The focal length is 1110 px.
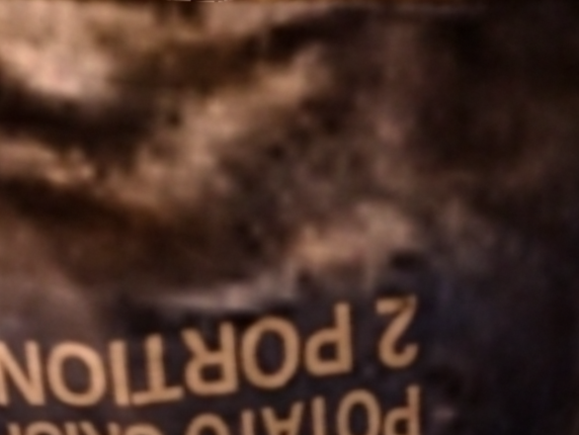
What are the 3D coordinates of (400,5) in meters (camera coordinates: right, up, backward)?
(0.014, 0.027, -0.146)

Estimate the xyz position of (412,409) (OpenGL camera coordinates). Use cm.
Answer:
(1.6, -2.5, -14.6)

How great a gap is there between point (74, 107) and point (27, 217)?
0.64 inches

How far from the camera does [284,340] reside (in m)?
0.141

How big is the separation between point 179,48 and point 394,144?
30 millimetres

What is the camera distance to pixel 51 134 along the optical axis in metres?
0.140

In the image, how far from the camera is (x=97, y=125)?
0.142m

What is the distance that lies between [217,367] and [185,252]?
0.015m

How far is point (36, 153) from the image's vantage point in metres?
0.138

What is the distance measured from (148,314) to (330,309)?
0.077 feet

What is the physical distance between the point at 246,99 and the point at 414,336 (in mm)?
38

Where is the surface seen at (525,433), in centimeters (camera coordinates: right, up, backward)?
(3.2, -2.9, -15.3)

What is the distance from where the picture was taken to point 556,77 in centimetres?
15.1

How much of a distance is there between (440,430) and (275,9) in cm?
5.9

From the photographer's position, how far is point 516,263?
14.8cm

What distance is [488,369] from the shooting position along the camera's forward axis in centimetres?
14.9

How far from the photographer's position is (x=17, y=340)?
137 millimetres

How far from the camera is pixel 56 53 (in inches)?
5.57
